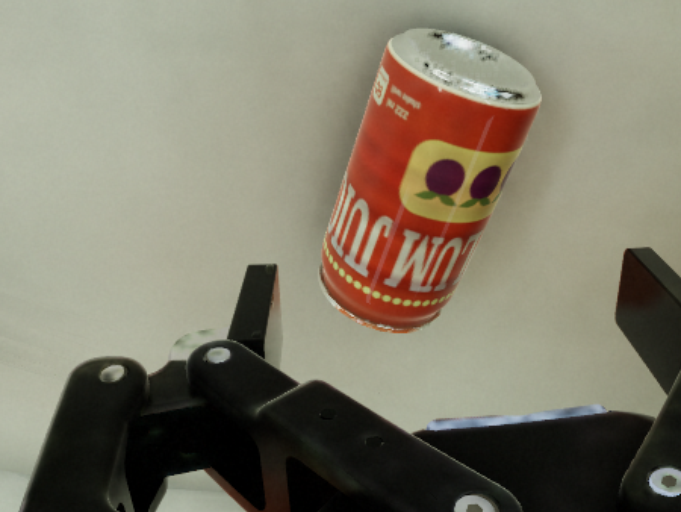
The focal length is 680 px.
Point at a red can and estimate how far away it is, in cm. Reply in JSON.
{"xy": [389, 209], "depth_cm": 22.6}
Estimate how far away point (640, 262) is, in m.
0.146
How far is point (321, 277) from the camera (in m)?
0.266
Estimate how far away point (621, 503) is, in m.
0.072
